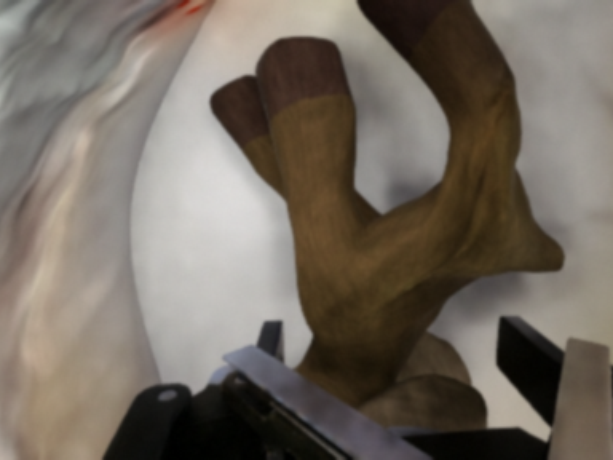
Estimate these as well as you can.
[request] Would you say the spot at (412, 246) or the spot at (486, 291) is farther from the camera?
A. the spot at (486, 291)
B. the spot at (412, 246)
[reply] A
[request] How far into the scene is the spot at (99, 427), counting from the camera?
A. 6 inches
B. 12 inches
C. 9 inches
[reply] A
[request] Given 9.7 inches, is the brown plush moose near (465, 226) nearer the camera than that?
A. No
B. Yes
[reply] B
[request] I want to know how far the spot at (412, 246) is from the spot at (47, 297).
A. 10 inches
B. 5 inches
[reply] B
[request] What is the depth value of the spot at (42, 286)?
A. 1 inch
B. 11 inches
C. 3 inches
D. 5 inches
[reply] D
[request] Distance of the spot at (454, 74) from the lens?
A. 3 inches
B. 5 inches
[reply] B
[request] Estimate the distance from the camera to the spot at (486, 189).
A. 3 inches
B. 5 inches
[reply] B
[request] How far does the camera sit from the spot at (47, 297)?
A. 3 inches
B. 5 inches
[reply] B
